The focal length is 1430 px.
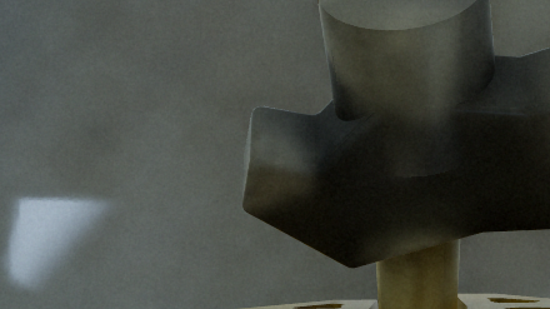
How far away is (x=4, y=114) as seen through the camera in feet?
0.687

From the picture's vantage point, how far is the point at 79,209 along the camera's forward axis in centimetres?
22.1

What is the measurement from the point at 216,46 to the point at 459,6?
71 mm

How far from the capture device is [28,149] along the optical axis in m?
0.213

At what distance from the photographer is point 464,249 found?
0.221 m

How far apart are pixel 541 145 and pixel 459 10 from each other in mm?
16

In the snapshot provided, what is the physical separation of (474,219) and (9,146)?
9.2 centimetres

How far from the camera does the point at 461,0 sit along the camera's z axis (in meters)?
0.133

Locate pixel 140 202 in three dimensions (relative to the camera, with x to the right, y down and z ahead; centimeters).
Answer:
(-2.0, 0.7, 21.9)

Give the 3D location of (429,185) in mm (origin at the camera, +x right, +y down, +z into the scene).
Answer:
(15, 3, 140)

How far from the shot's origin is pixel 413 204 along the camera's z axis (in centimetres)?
14.2

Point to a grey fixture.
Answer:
(436, 124)

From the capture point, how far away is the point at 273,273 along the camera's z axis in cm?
22.7

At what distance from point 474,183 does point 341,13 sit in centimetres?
2.2

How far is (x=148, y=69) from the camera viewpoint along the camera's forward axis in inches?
7.96
